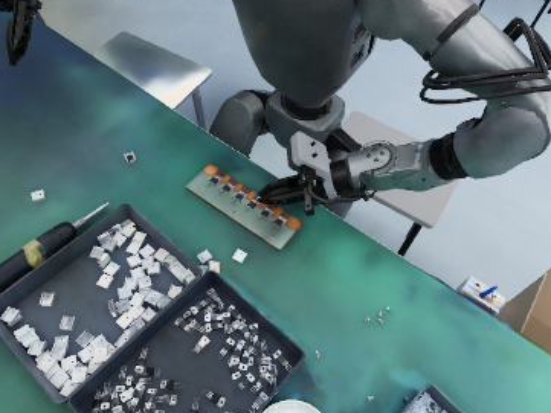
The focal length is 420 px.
1. whether the spot at pixel 205,401 is farther from the viewer than the white grounding box near 473,294
Yes or no?
no
2. How far do you reckon the white grounding box near 473,294 is from the spot at pixel 37,232? Tell me briefly.
It comes to 24.6 inches.
3. Looking at this photo, what's the depth of the spot at pixel 400,64? Tell me briefly.
The depth is 81.0 inches.
4. I'm checking: the spot at pixel 37,232 further than 11 inches from the camera? Yes or no?
yes
5. I need to know: is the spot at pixel 438,332 over 50 inches from the camera? Yes or no?
no
6. Give the depth of the spot at pixel 29,195 relative to the camera. Tell me briefly.
The spot at pixel 29,195 sits about 25.2 inches away.
7. Work out how far the spot at pixel 29,195 is from the spot at pixel 438,332. Tell me briefly.
Somewhere around 24.6 inches.
8. Please compute the straight-line distance between the spot at pixel 205,401 and the spot at pixel 32,224. Tell me briefly.
14.2 inches or so.
